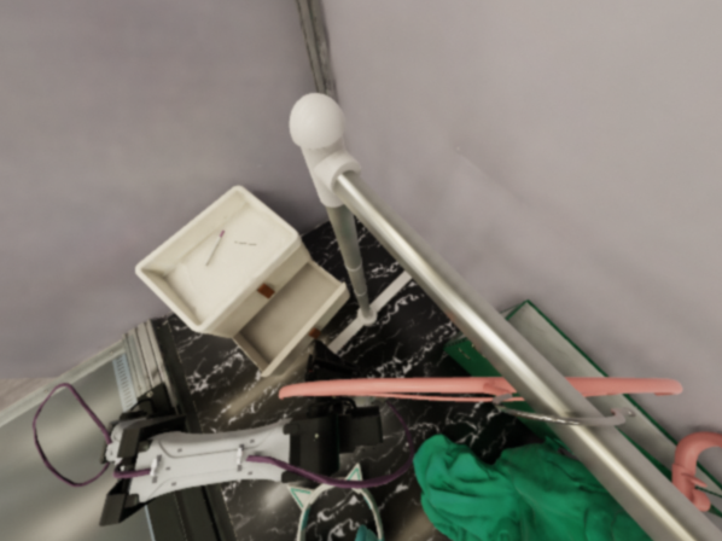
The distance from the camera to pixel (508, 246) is 13.2 inches.
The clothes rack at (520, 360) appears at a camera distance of 3.9 inches.
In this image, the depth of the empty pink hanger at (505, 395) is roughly 5.1 inches.
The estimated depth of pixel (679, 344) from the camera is 8.7 inches.
